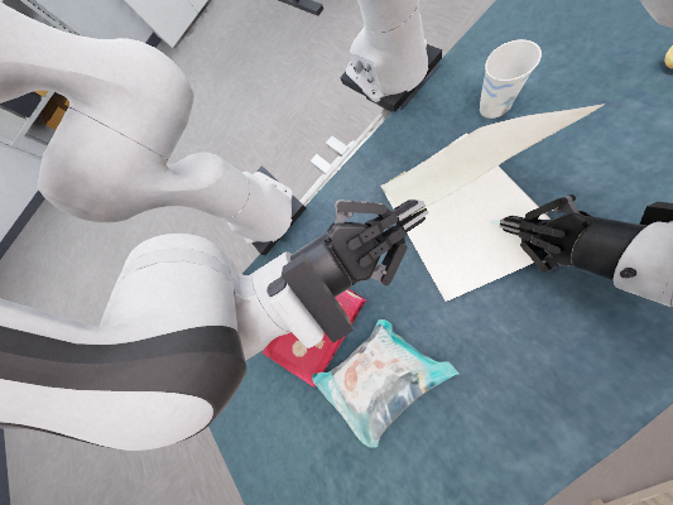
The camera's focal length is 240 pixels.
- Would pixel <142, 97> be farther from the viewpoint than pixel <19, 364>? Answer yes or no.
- Yes.
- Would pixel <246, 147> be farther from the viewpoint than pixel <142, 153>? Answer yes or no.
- Yes.
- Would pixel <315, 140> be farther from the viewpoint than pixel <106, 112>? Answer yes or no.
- Yes.
